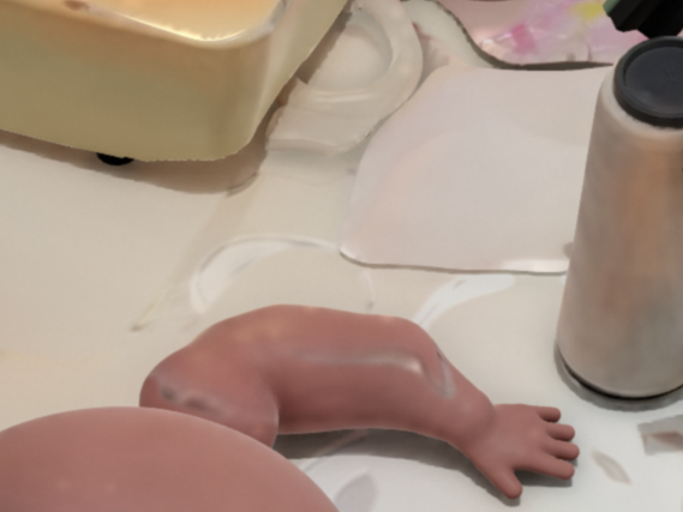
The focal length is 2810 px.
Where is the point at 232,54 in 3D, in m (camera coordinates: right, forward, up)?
(-0.037, 0.939, 0.068)

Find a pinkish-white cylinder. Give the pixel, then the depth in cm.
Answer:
(660, 116), 84.0 cm

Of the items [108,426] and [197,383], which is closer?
[108,426]

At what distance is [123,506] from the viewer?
0.728 meters

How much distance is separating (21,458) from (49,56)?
255 mm

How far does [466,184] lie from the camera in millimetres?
994

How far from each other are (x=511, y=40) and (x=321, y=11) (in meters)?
0.075

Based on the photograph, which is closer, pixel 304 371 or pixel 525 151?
pixel 304 371

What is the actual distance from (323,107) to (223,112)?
0.060 m

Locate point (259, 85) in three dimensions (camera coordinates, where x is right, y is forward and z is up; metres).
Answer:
(-0.028, 0.960, 0.058)

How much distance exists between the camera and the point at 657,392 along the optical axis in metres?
0.922

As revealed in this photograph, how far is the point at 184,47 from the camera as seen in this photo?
939 millimetres

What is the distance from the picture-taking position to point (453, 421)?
2.939 ft

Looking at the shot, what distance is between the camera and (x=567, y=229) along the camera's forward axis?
977mm

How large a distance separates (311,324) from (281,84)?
132mm

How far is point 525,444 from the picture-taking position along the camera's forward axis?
0.901 metres

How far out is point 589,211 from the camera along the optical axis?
88.0 centimetres

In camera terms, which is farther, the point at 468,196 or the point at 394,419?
the point at 468,196
